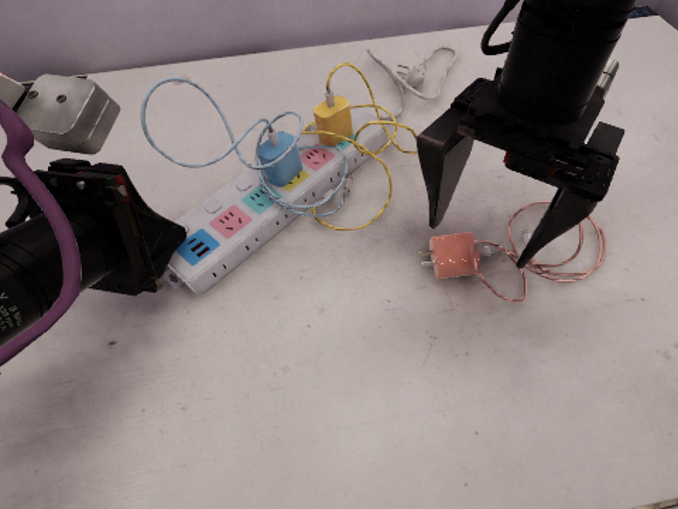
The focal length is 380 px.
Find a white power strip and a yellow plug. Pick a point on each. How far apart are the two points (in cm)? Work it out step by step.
White power strip: pixel (215, 219), depth ≈ 40.3 cm
Yellow plug: pixel (335, 115), depth ≈ 43.0 cm
Offset across the image ≈ 17.4 cm
Depth offset = 43.0 − 40.3 = 2.7 cm
Distance = √(offset across the image² + depth offset²) = √(17.4² + 2.7²) = 17.6 cm
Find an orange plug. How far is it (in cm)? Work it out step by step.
Position in the image: (456, 259)
Edge pixels: (444, 234), (449, 276)
Size in pixels = √((449 − 444)² + (276 − 234)²) = 42 px
Real size ≈ 4.3 cm
Distance from the camera = focal length × real size ÷ size in pixels = 380 × 4.3 ÷ 42 = 38.9 cm
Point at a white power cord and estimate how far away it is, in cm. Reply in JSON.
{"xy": [397, 75], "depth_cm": 53.6}
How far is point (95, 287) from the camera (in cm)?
31.2
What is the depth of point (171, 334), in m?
0.365
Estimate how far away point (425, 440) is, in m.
0.308
